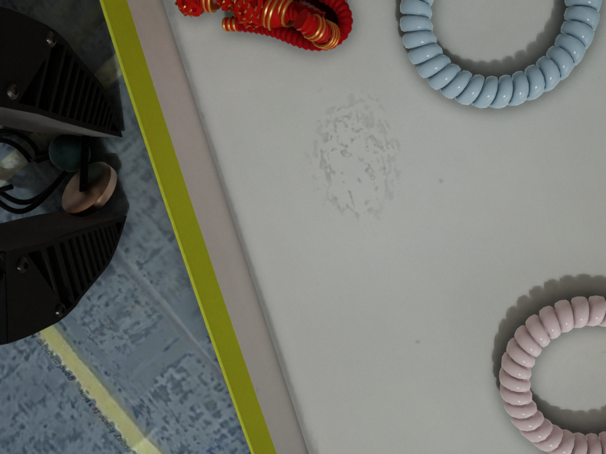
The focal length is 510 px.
Question: Estimate the real-world distance between pixel 22,268 and the black hair tie near 89,190.
Answer: 53 millimeters.

Question: Estimate the real-world distance between the pink spiral hair tie near 530,334 and pixel 576,274.
Answer: 25 millimeters.

Question: Estimate the real-world distance between pixel 164,446 and the blue spiral hair tie near 469,92.
Answer: 164 millimeters.

